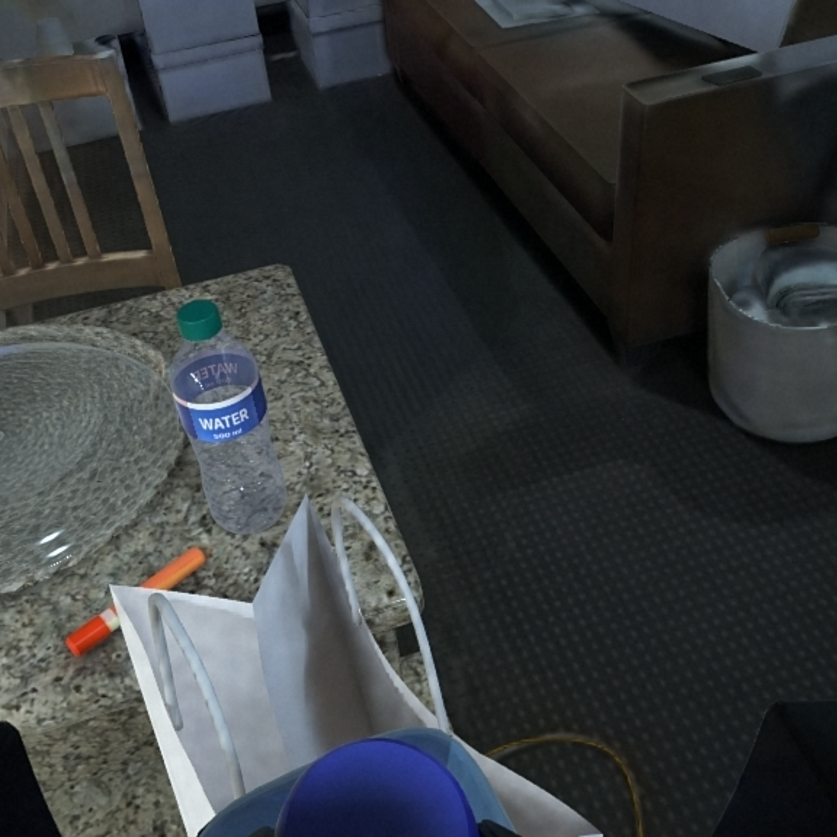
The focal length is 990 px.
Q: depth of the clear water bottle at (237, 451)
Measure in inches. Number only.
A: 28.8
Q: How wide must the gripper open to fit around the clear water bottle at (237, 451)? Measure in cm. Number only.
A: 5.9
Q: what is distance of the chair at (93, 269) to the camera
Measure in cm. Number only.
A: 156.5
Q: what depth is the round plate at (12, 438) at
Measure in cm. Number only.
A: 86.7
